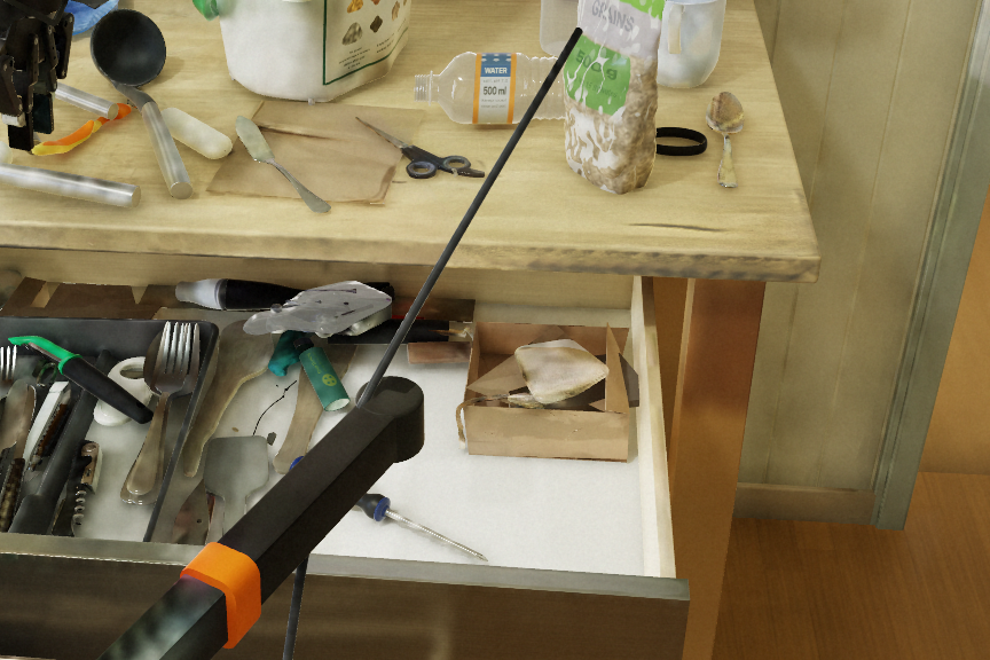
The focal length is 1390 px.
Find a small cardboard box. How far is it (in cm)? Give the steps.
Position in the image: (576, 403)
Edge pixels: (465, 385), (639, 393)
Size in the image = sqrt((639 - 465)^2 + (393 - 385)^2) = 174 px
Actual size ≈ 16.0 cm
Distance = focal length * actual size / size in the image = 1390 * 16.0 / 174 = 127.8 cm
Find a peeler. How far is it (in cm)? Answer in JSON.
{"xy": [86, 369], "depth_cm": 131.8}
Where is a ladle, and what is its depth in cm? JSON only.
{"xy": [136, 47], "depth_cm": 150.4}
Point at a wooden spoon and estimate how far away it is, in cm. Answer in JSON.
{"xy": [256, 350], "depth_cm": 138.5}
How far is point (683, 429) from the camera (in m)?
1.304
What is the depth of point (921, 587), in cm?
209.0
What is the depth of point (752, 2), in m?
1.664
